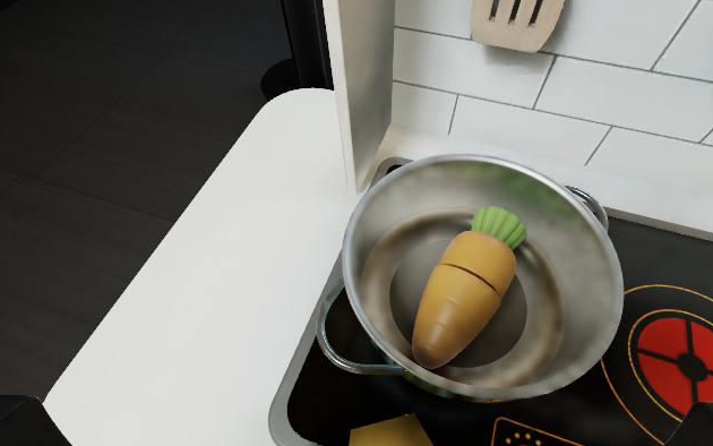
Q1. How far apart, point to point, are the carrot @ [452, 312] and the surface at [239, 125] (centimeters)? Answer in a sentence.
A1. The distance from the carrot @ [452, 312] to the surface at [239, 125] is 109.8 cm.

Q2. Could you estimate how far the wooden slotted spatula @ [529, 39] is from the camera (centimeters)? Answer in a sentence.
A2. The wooden slotted spatula @ [529, 39] sits 18.5 cm from the camera.

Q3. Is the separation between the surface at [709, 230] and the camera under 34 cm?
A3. Yes

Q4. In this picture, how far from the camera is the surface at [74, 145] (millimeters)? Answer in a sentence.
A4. The surface at [74, 145] sits 1122 mm from the camera.

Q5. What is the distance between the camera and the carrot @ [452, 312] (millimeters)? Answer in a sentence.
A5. From the viewpoint of this photo, the carrot @ [452, 312] is 165 mm away.

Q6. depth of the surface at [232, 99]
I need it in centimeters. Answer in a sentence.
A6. From the viewpoint of this photo, the surface at [232, 99] is 120.6 cm away.

